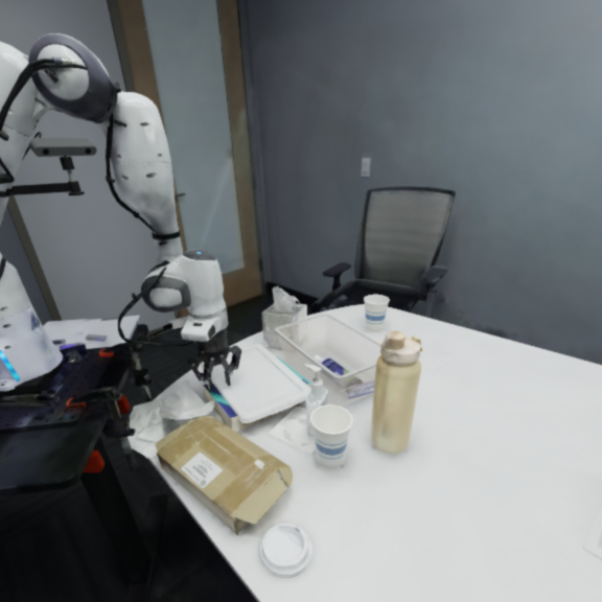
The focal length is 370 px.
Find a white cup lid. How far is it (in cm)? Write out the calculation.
Position in the image: (288, 541)
Opposite edges: (258, 550), (312, 550)
Size in the image = 312 - 258 = 54 px
True size ≈ 9.2 cm
Distance = focal length × true size / size in the image = 370 × 9.2 / 54 = 63.0 cm
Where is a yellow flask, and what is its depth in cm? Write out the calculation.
Position in the image: (391, 391)
Opposite edges: (373, 403), (414, 407)
Size in the image = √((414 - 373)² + (407 - 403)²) = 41 px
True size ≈ 8.3 cm
Distance = focal length × true size / size in the image = 370 × 8.3 / 41 = 74.9 cm
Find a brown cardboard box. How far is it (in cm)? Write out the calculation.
Position in the image: (213, 464)
Opposite edges: (194, 496), (246, 438)
Size in the image = √((246 - 194)² + (496 - 438)²) = 78 px
True size ≈ 15.8 cm
Distance = focal length × true size / size in the image = 370 × 15.8 / 78 = 74.9 cm
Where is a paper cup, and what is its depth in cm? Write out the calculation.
Position in the image: (332, 453)
Opposite edges: (329, 404), (339, 467)
Size in the image = √((339 - 329)² + (467 - 404)²) = 64 px
True size ≈ 13.4 cm
Distance = focal length × true size / size in the image = 370 × 13.4 / 64 = 77.5 cm
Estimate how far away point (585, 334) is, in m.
1.908
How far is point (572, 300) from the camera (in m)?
1.895
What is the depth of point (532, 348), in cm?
117.4
